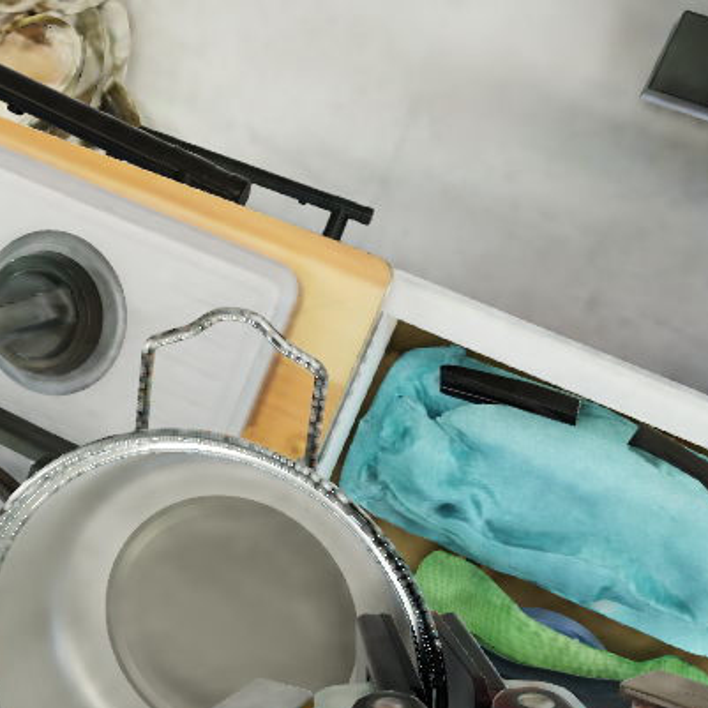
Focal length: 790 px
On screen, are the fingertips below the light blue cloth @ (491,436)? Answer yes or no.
yes
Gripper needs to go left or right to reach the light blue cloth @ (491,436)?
right
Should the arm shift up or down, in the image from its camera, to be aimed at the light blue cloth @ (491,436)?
up
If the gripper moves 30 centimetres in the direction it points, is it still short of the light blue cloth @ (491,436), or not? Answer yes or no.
no
